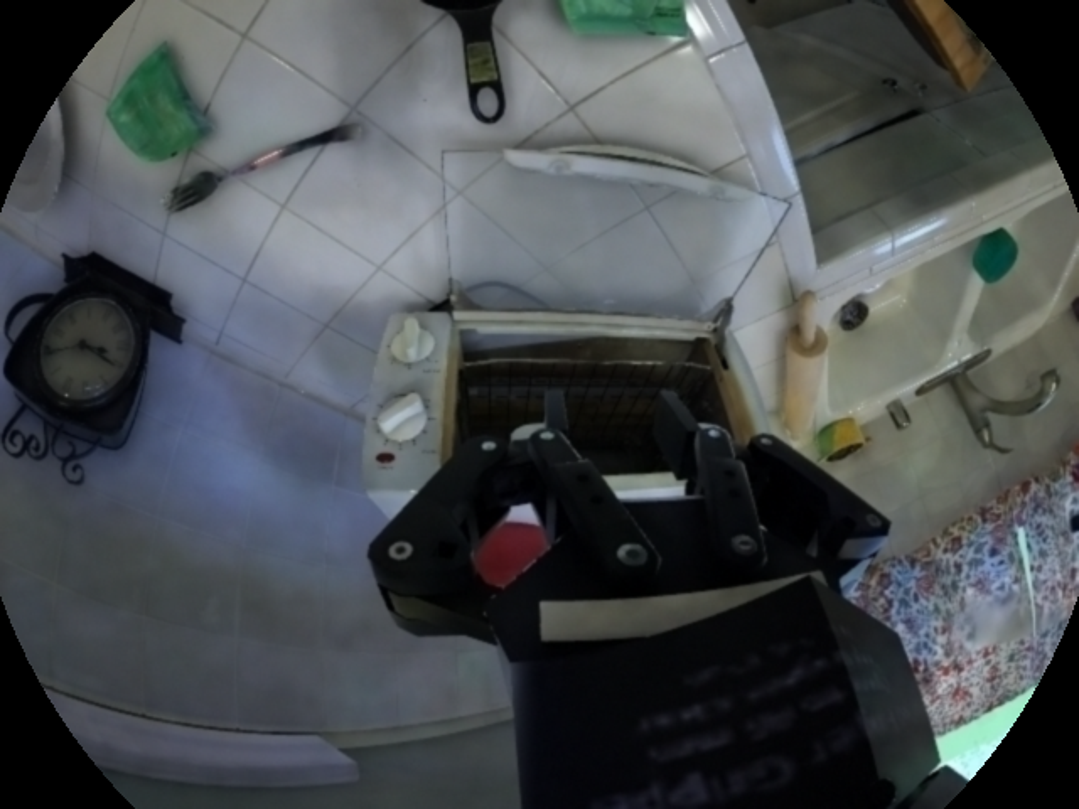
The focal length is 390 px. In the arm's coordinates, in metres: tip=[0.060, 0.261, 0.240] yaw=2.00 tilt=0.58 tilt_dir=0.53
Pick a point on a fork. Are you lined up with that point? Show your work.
Fork: pixel (338, 133)
Going straight down, the gripper lands at: (566, 204)
Error right in the picture ≈ -0.166 m
Error up in the picture ≈ 0.065 m
Picture right, in the arm's axes = (cos(yaw), sin(yaw)) = (cos(2.00), sin(2.00)) = (-0.416, 0.909)
Picture up, in the arm's axes = (-sin(yaw), cos(yaw)) = (-0.909, -0.416)
Move = error right * picture right + error up * picture up = -0.166 * (-0.416, 0.909) + 0.065 * (-0.909, -0.416) = (0.010, -0.178) m
Target = tip + move = (0.060, 0.261) + (0.010, -0.178) = (0.070, 0.083) m
Length of the move = sqrt(0.010^2 + (-0.178)^2) = 0.178 m
Lined up (within 0.02 m)? 0.178 >= 0.02, so no
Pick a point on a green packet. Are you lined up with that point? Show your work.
Green packet: pixel (193, 128)
Going straight down, the gripper lands at: (566, 204)
Error right in the picture ≈ -0.285 m
Error up in the picture ≈ 0.114 m
Picture right, in the arm's axes = (cos(yaw), sin(yaw)) = (cos(2.00), sin(2.00)) = (-0.416, 0.909)
Picture up, in the arm's axes = (-sin(yaw), cos(yaw)) = (-0.909, -0.416)
Move = error right * picture right + error up * picture up = -0.285 * (-0.416, 0.909) + 0.114 * (-0.909, -0.416) = (0.015, -0.306) m
Target = tip + move = (0.060, 0.261) + (0.015, -0.306) = (0.075, -0.045) m
Length of the move = sqrt(0.015^2 + (-0.306)^2) = 0.306 m
Lined up (within 0.02 m)? 0.306 >= 0.02, so no
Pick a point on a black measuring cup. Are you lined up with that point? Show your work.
Black measuring cup: pixel (479, 32)
Going straight down, the gripper lands at: (566, 204)
Error right in the picture ≈ -0.054 m
Error up in the picture ≈ 0.127 m
Picture right, in the arm's axes = (cos(yaw), sin(yaw)) = (cos(2.00), sin(2.00)) = (-0.416, 0.909)
Picture up, in the arm's axes = (-sin(yaw), cos(yaw)) = (-0.909, -0.416)
Move = error right * picture right + error up * picture up = -0.054 * (-0.416, 0.909) + 0.127 * (-0.909, -0.416) = (-0.093, -0.102) m
Target = tip + move = (0.060, 0.261) + (-0.093, -0.102) = (-0.033, 0.159) m
Length of the move = sqrt((-0.093)^2 + (-0.102)^2) = 0.138 m
Lined up (within 0.02 m)? 0.138 >= 0.02, so no
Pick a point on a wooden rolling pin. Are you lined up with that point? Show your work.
Wooden rolling pin: pixel (803, 380)
Going straight down, the gripper lands at: (566, 204)
Error right in the picture ≈ 0.342 m
Error up in the picture ≈ -0.220 m
Picture right, in the arm's axes = (cos(yaw), sin(yaw)) = (cos(2.00), sin(2.00)) = (-0.416, 0.909)
Picture up, in the arm's axes = (-sin(yaw), cos(yaw)) = (-0.909, -0.416)
Move = error right * picture right + error up * picture up = 0.342 * (-0.416, 0.909) + (-0.220) * (-0.909, -0.416) = (0.058, 0.402) m
Target = tip + move = (0.060, 0.261) + (0.058, 0.402) = (0.118, 0.663) m
Length of the move = sqrt(0.058^2 + 0.402^2) = 0.406 m
Lined up (within 0.02 m)? 0.406 >= 0.02, so no
